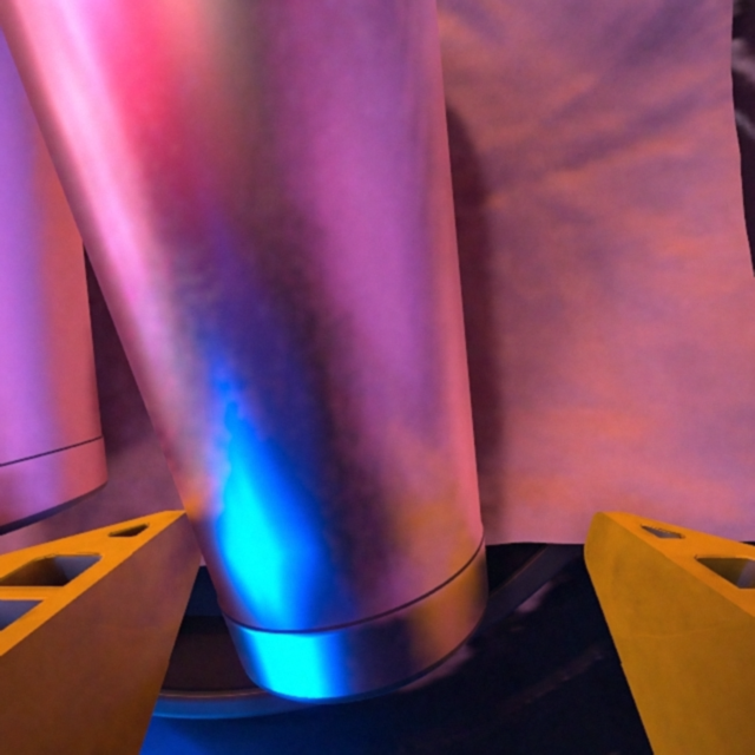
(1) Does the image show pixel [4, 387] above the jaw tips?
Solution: Yes.
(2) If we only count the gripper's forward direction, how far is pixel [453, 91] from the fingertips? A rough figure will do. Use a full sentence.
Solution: For the fingertips to be even with pixel [453, 91], the arm must advance 9 cm.
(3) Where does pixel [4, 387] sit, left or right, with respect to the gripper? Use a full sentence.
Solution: From the hand's current position, pixel [4, 387] is to the left.
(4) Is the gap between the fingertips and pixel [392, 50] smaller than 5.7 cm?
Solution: no
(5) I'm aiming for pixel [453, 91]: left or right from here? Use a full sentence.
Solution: To line up with pixel [453, 91], the gripper must shift right.
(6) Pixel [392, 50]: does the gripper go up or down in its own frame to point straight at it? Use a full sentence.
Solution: In the gripper frame, pointing straight at pixel [392, 50] requires the gripper to move up.
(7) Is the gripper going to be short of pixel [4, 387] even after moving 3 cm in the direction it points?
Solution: no
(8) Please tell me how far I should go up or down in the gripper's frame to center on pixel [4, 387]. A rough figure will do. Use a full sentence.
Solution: For the arm to point straight at pixel [4, 387], its up/down shift in gripper coordinates is 3 cm up.
